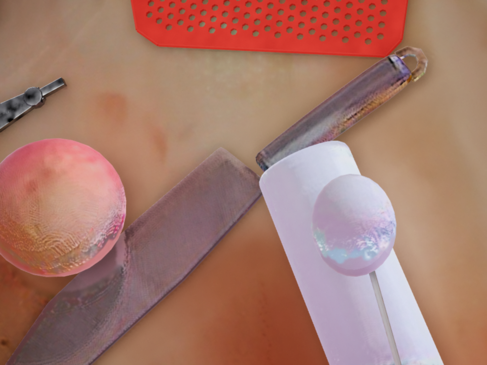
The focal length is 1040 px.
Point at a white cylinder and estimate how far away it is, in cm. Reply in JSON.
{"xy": [352, 239], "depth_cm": 44.2}
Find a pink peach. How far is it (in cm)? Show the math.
Pixel: (64, 184)
Endpoints: (63, 138), (63, 276)
Size in pixels = 276 - 138 = 138 px
Actual size ≈ 7.3 cm
Distance = focal length × actual size / size in pixels = 1040 × 7.3 / 138 = 55.0 cm
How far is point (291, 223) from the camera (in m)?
0.53
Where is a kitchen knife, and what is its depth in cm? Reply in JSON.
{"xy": [94, 318], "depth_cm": 57.5}
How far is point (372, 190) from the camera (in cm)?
44.9
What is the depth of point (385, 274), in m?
0.51
